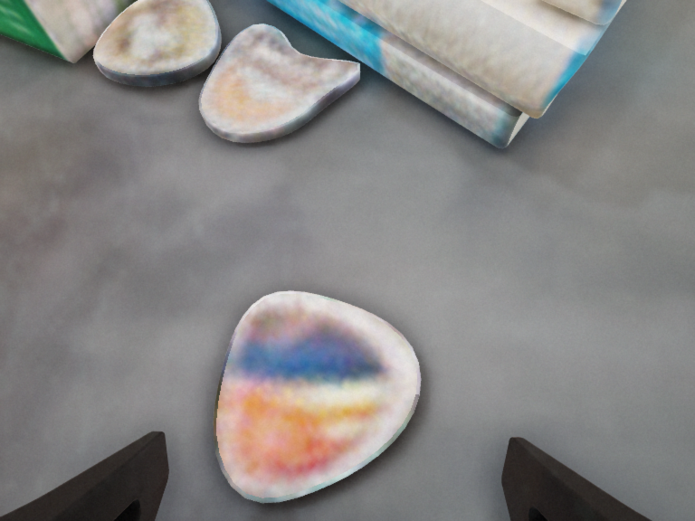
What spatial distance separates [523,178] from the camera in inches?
6.98

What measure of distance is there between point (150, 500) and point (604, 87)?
23.5cm

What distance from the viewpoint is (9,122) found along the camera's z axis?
0.192 meters

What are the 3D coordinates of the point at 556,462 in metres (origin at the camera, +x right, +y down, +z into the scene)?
(0.043, 0.041, 0.088)

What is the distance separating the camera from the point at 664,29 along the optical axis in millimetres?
217

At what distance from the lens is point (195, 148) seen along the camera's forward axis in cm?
18.5

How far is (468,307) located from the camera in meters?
0.153

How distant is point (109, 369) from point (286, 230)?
7.7cm

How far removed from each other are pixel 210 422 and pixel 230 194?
3.44 inches

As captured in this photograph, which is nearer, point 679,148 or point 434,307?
point 434,307

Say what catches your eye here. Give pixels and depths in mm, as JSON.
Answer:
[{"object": "beige disc", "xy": [164, 33], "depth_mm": 207}]

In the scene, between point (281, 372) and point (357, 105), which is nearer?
point (281, 372)

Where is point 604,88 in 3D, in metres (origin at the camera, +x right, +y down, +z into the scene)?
(0.119, -0.080, 0.199)

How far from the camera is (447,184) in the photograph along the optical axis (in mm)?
176

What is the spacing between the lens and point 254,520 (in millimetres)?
125

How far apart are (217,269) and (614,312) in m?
0.144

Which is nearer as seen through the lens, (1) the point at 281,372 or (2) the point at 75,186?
(1) the point at 281,372

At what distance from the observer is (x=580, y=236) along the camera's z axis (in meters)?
0.165
